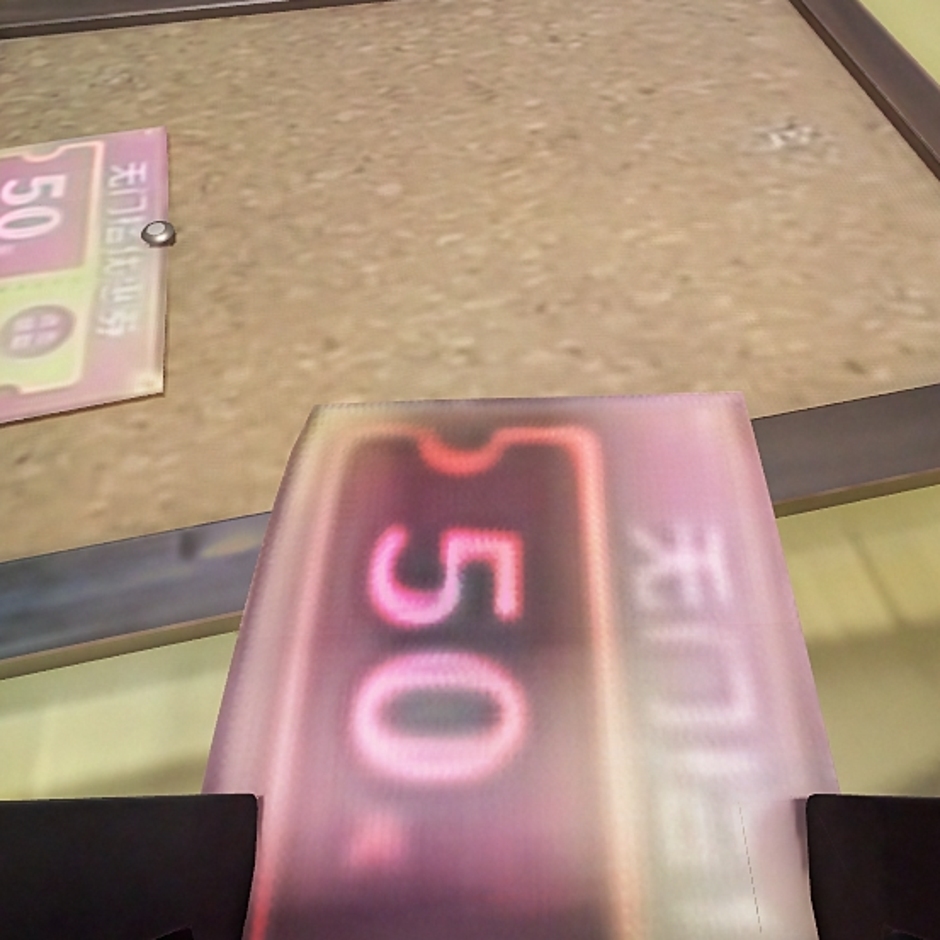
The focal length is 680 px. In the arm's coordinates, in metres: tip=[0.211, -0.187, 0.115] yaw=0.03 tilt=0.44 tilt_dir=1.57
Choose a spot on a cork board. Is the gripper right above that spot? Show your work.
Cork board: pixel (451, 128)
Where the gripper would land: (514, 850)
Offset right in the image: about -0.024 m
Offset up in the image: about 0.237 m
Image right, in the arm's axes = (cos(yaw), sin(yaw)) = (cos(0.03), sin(0.03)) = (1.000, 0.030)
Image up, in the arm's axes = (-sin(yaw), cos(yaw)) = (-0.030, 1.000)
Move = offset right * image right + offset up * image up = -0.024 * (1.000, 0.030) + 0.237 * (-0.030, 1.000) = (-0.031, 0.236) m
Goal = tip + move = (0.211, -0.187) + (-0.031, 0.236) = (0.180, 0.049) m
Distance to move = sqrt((-0.031)^2 + 0.236^2) = 0.238 m
Lined up (within 0.02 m)? 0.238 >= 0.02, so no
